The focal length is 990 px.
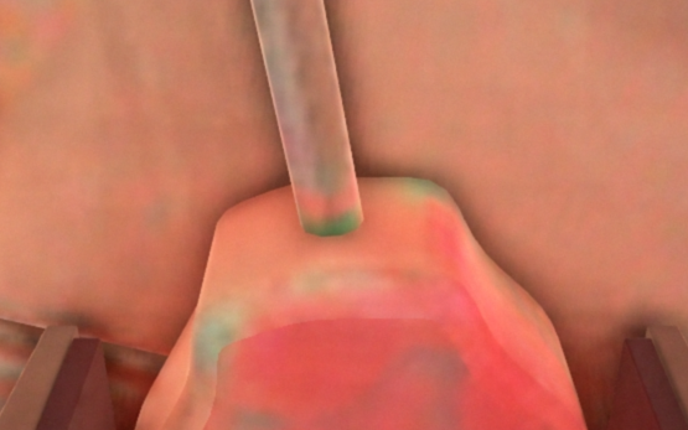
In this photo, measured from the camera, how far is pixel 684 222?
0.363 ft

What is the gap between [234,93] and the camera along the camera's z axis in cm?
10.3

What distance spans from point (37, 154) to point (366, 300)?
1.64 inches

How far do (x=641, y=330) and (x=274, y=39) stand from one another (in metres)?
0.060

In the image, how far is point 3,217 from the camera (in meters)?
0.112

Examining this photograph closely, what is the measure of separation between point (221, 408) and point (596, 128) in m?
0.049

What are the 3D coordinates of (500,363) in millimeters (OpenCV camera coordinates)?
(15, 14, 95)

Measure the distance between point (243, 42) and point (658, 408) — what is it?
58 mm

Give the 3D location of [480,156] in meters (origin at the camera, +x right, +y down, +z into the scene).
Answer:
(0.015, -0.006, 0.107)

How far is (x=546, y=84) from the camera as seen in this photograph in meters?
0.102

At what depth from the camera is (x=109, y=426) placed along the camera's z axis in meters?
0.119

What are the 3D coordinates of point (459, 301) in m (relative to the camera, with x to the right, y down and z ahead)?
(0.011, 0.008, 0.091)

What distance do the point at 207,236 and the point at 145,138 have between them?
1.4 cm

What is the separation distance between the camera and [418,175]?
4.26 inches

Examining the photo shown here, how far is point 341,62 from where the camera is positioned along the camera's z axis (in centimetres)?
10.1

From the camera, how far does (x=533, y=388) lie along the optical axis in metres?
0.097

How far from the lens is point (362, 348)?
0.303 feet
